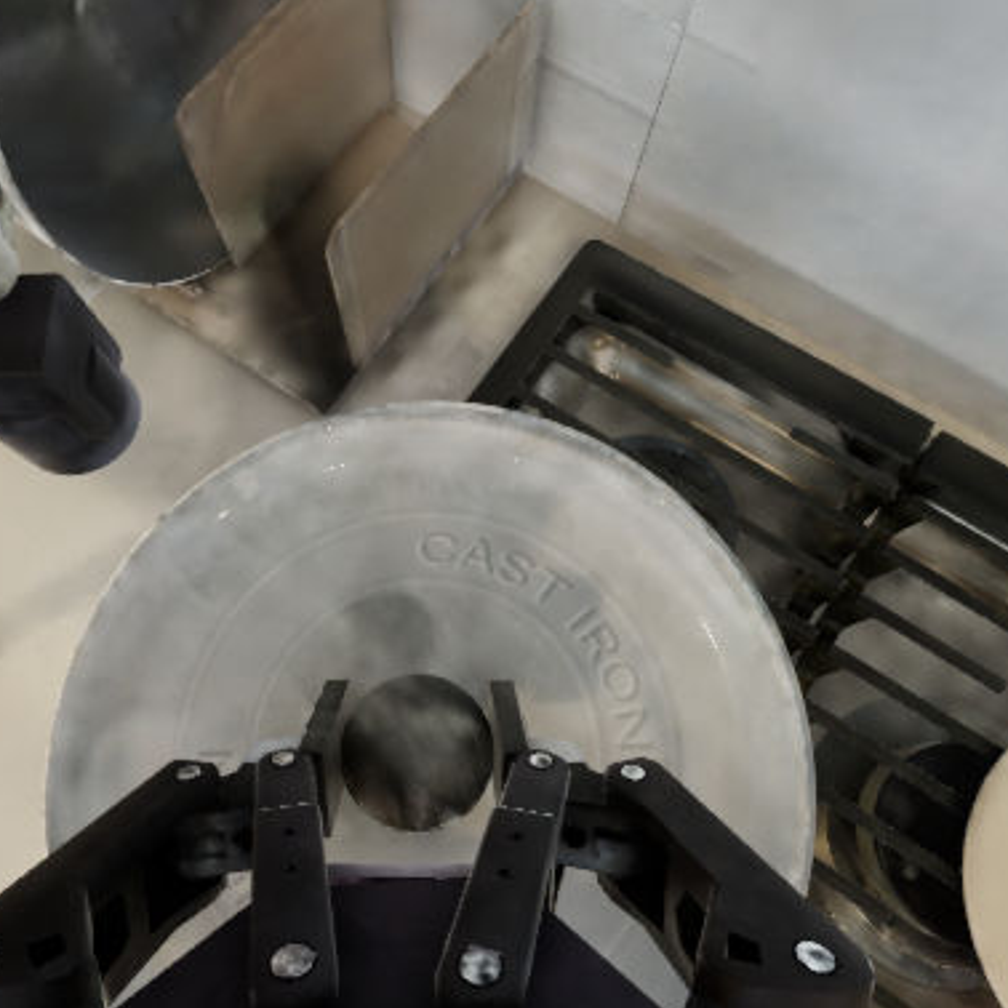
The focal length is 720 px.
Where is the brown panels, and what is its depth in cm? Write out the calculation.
Pixel: (265, 137)
Edge pixels: (224, 56), (461, 245)
Size in the image = sqrt((461 - 224)**2 + (245 - 56)**2) = 303 px
Physical size ~ 18.0 cm
Distance from the camera = focal length * physical size / size in the image = 720 * 18.0 / 303 = 42.8 cm
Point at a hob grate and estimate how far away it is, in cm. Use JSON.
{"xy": [812, 657], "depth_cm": 40.6}
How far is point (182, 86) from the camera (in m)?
0.512
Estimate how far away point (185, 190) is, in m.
0.515
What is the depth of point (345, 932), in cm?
11.0
